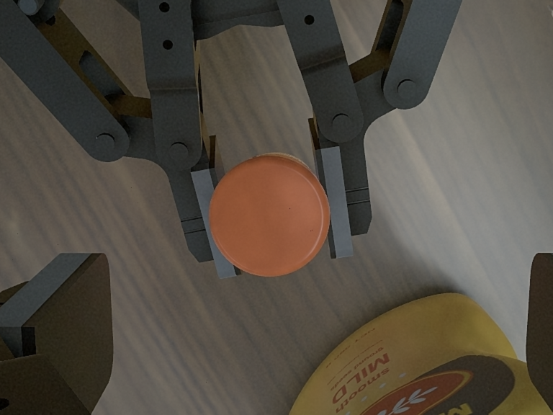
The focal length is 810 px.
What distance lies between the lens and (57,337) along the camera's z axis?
0.347 feet

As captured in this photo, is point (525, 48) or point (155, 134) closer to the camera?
point (155, 134)

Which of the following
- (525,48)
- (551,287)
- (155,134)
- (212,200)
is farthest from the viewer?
(525,48)

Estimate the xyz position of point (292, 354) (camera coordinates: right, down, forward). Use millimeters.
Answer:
(7, 60, 331)

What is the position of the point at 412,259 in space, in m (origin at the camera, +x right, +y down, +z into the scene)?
(0.055, 0.021, 0.327)

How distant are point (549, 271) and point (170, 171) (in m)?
0.123

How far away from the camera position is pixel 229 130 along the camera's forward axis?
325 millimetres

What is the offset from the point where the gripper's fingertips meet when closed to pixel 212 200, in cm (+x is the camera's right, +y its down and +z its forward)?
(-2.2, -1.9, 4.5)

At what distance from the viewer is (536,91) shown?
0.321 metres

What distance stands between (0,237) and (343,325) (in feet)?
0.473

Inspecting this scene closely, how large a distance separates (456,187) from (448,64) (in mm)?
49

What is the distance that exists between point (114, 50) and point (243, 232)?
0.169 m

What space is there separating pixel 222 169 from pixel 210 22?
2.04 inches

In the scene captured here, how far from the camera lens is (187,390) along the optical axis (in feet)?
1.094

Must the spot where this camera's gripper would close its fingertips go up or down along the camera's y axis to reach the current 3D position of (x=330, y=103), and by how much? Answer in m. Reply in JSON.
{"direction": "up", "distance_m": 0.044}

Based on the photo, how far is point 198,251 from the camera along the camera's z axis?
234mm

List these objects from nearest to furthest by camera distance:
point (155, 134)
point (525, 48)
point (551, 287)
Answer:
point (551, 287)
point (155, 134)
point (525, 48)

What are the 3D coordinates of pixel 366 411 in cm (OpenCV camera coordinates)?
(2.6, 6.0, 23.8)

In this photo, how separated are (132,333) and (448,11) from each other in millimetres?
195

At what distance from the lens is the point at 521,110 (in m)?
0.321

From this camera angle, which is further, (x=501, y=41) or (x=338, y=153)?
(x=501, y=41)

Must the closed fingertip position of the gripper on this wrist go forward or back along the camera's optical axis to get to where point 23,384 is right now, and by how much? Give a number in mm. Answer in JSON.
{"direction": "back", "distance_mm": 69}

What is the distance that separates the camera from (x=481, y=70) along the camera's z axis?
0.321 meters

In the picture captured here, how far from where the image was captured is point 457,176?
0.324 meters

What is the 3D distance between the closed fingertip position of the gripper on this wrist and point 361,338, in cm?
17.7

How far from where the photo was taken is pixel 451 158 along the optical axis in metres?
0.323
